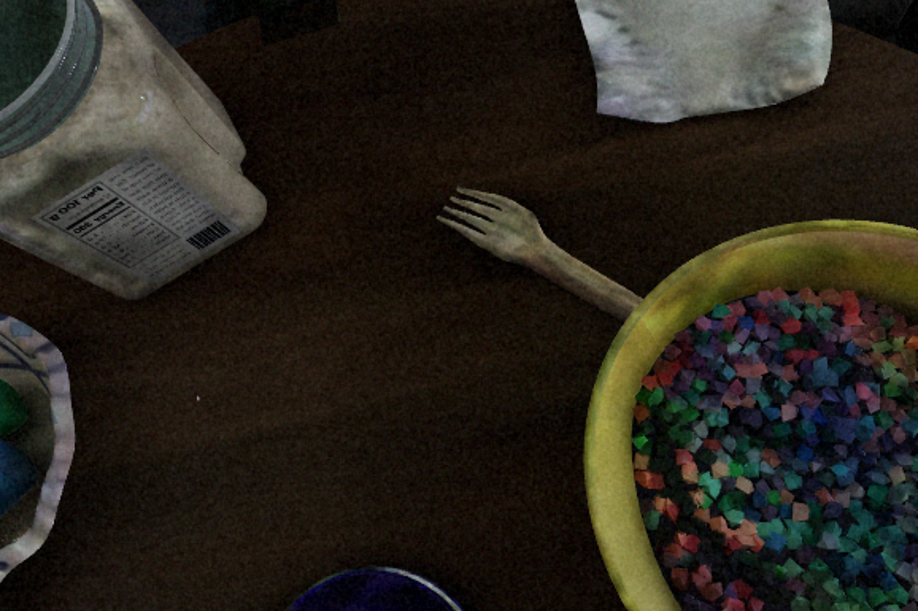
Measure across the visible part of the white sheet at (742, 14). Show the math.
Real size ≈ 11.8 cm
Edge pixels: (586, 37), (827, 2)
Apparent size = √((827 - 586)² + (37 - 2)²) = 244 px
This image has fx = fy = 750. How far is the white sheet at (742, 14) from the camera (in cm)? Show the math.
Depth = focal length · real size / apparent size = 750 · 11.8 / 244 = 36.3 cm
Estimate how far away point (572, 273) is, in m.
0.353
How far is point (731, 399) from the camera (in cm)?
28.2
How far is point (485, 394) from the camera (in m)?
0.343
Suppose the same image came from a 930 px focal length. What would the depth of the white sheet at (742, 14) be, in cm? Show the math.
Depth = focal length · real size / apparent size = 930 · 11.8 / 244 = 45.0 cm
